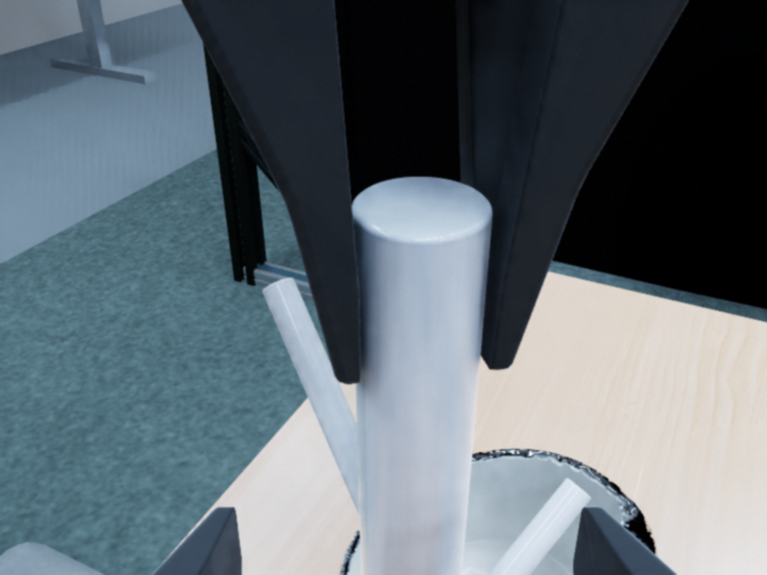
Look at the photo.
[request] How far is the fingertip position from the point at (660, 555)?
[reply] 13.1 inches
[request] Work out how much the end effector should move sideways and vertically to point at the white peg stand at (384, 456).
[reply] Left by 0.1 inches, then up by 0.4 inches
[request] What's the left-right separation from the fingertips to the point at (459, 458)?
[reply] Right by 0.3 inches
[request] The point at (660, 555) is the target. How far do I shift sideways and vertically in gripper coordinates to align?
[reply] Right by 5.7 inches, then down by 8.8 inches
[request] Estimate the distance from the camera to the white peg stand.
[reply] 4.8 inches
